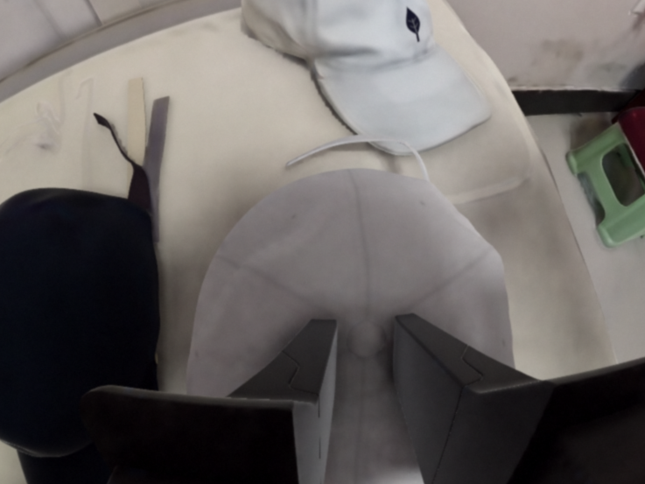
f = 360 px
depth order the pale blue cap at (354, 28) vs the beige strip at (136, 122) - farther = The beige strip.
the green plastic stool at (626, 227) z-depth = 70 centimeters.
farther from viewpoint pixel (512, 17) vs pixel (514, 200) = Pixel (512, 17).
